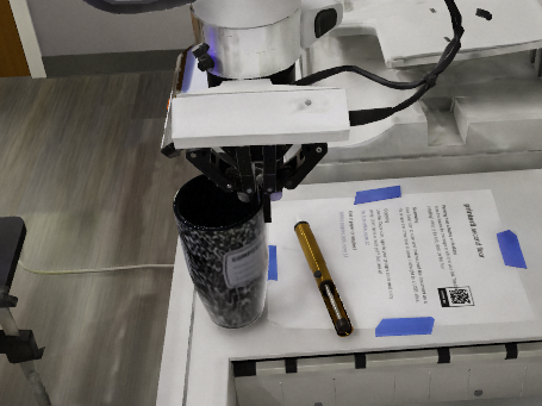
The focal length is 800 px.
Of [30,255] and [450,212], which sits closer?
[450,212]

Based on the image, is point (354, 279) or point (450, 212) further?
point (450, 212)

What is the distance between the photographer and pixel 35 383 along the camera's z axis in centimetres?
111.1

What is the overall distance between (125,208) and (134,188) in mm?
104

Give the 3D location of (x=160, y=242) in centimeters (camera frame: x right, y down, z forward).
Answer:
(-33.8, 12.0, 246.2)

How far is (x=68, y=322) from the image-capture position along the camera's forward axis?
2.23m

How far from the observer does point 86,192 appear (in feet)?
8.79

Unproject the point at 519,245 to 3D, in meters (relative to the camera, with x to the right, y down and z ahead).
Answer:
(0.287, 0.049, 0.911)

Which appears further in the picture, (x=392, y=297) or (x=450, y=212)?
(x=450, y=212)

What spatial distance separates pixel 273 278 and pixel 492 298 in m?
0.24

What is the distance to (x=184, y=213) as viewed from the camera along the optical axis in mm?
794

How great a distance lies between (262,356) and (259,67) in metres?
0.33

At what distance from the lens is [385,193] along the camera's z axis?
100.2 cm

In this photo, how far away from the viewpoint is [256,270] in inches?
31.13

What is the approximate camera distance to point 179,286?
0.92 metres

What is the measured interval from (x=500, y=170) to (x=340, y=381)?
0.37m

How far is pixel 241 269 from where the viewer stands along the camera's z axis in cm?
77.5
